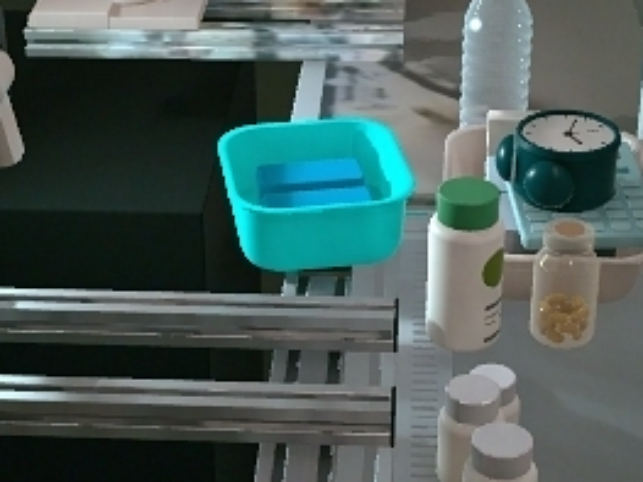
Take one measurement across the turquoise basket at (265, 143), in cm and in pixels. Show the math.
Physical size ~ 14.4 cm
Edge pixels: (232, 200), (415, 185)
Size in the image = sqrt((415 - 232)**2 + (200 - 185)**2) = 184 px
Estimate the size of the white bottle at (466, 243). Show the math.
Physical size ~ 12.8 cm
Edge pixels: (463, 351), (468, 176)
Size in the image = sqrt((468 - 463)**2 + (351 - 176)**2) = 175 px
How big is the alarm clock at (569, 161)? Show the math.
Physical size ~ 8.9 cm
Edge pixels: (496, 161), (615, 161)
Size in the image = 615 - 496 = 119 px
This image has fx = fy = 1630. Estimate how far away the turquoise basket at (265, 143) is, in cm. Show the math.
Distance from the camera = focal length * physical size / size in the image = 1630 * 14.4 / 184 = 127.6 cm
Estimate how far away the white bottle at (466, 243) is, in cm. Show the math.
Distance from the camera = focal length * physical size / size in the image = 1630 * 12.8 / 175 = 119.2 cm
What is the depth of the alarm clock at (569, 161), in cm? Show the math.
Distance from the camera = focal length * physical size / size in the image = 1630 * 8.9 / 119 = 121.9 cm
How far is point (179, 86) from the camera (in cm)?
192.9
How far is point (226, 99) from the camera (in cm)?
189.6
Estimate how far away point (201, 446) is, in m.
1.80
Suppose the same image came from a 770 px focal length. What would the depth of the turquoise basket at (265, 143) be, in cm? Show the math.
Distance from the camera = focal length * physical size / size in the image = 770 * 14.4 / 184 = 60.3 cm
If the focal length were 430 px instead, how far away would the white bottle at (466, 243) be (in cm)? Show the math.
Distance from the camera = focal length * physical size / size in the image = 430 * 12.8 / 175 = 31.5 cm
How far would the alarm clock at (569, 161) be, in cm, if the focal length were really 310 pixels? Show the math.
Distance from the camera = focal length * physical size / size in the image = 310 * 8.9 / 119 = 23.2 cm
